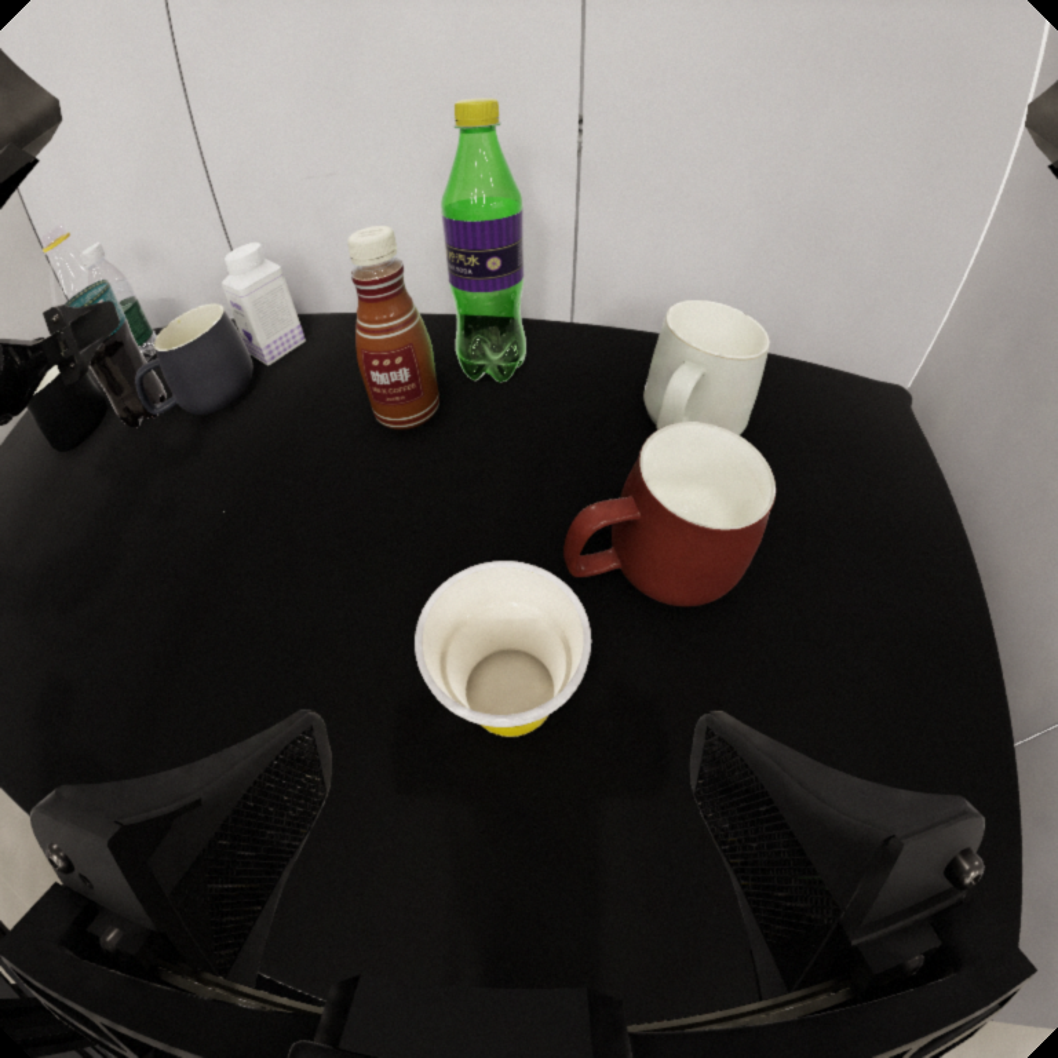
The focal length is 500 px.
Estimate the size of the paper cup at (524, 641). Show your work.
Physical size ≈ 7.4 cm
Endpoints: (415, 641), (590, 641)
Size in pixels = 590 - 415 = 175 px
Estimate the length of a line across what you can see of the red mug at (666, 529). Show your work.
Physical size ≈ 10.8 cm
Endpoints: (644, 595), (702, 423)
Size in pixels = √((702 - 644)² + (595 - 423)²) = 182 px
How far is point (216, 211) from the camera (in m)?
0.41
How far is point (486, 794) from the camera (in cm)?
24.4
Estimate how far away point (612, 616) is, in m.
0.31
